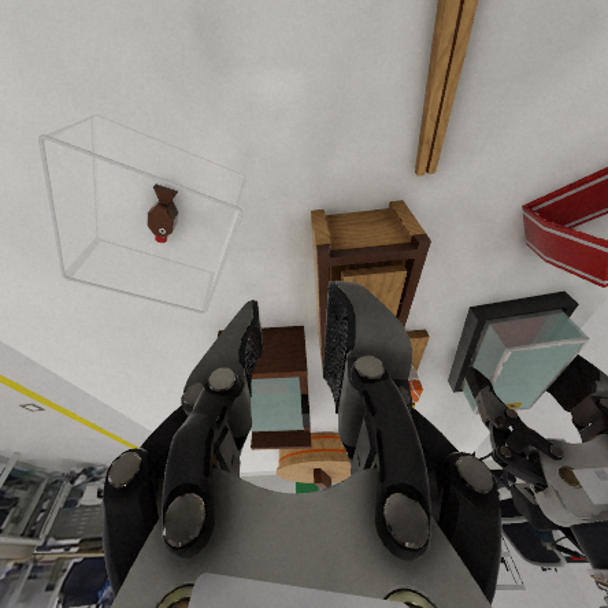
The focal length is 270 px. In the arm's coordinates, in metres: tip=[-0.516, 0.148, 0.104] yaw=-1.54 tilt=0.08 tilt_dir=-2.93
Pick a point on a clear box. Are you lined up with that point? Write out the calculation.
Clear box: pixel (96, 197)
Spot straight below the gripper: (289, 219)
Error right in the image ≈ -0.124 m
Error up in the image ≈ 0.025 m
Image right, in the arm's axes = (cos(yaw), sin(yaw)) = (cos(-1.54), sin(-1.54)) = (0.031, -1.000)
Image up, in the arm's axes = (-sin(yaw), cos(yaw)) = (1.000, 0.031)
Move = error right × image right + error up × image up = -0.124 × (0.031, -1.000) + 0.025 × (1.000, 0.031) = (0.021, 0.125) m
Target = tip + move = (-0.516, 0.148) + (0.021, 0.125) = (-0.495, 0.273) m
Length of the move = √(0.021² + 0.125²) = 0.127 m
Lined up (within 0.02 m)? 0.127 ≥ 0.02, so no
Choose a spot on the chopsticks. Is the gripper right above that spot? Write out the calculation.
Chopsticks: pixel (455, 17)
Spot straight below the gripper: (289, 219)
Error right in the image ≈ 0.073 m
Error up in the image ≈ 0.098 m
Image right, in the arm's axes = (cos(yaw), sin(yaw)) = (cos(-1.54), sin(-1.54)) = (0.031, -1.000)
Image up, in the arm's axes = (-sin(yaw), cos(yaw)) = (1.000, 0.031)
Move = error right × image right + error up × image up = 0.073 × (0.031, -1.000) + 0.098 × (1.000, 0.031) = (0.100, -0.070) m
Target = tip + move = (-0.516, 0.148) + (0.100, -0.070) = (-0.416, 0.078) m
Length of the move = √(0.100² + (-0.070)²) = 0.122 m
Lined up (within 0.02 m)? 0.122 ≥ 0.02, so no
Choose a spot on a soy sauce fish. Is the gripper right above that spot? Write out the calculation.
Soy sauce fish: pixel (160, 222)
Spot straight below the gripper: (289, 219)
Error right in the image ≈ -0.083 m
Error up in the image ≈ 0.012 m
Image right, in the arm's axes = (cos(yaw), sin(yaw)) = (cos(-1.54), sin(-1.54)) = (0.031, -1.000)
Image up, in the arm's axes = (-sin(yaw), cos(yaw)) = (1.000, 0.031)
Move = error right × image right + error up × image up = -0.083 × (0.031, -1.000) + 0.012 × (1.000, 0.031) = (0.009, 0.083) m
Target = tip + move = (-0.516, 0.148) + (0.009, 0.083) = (-0.507, 0.231) m
Length of the move = √(0.009² + 0.083²) = 0.083 m
Lined up (within 0.02 m)? 0.083 ≥ 0.02, so no
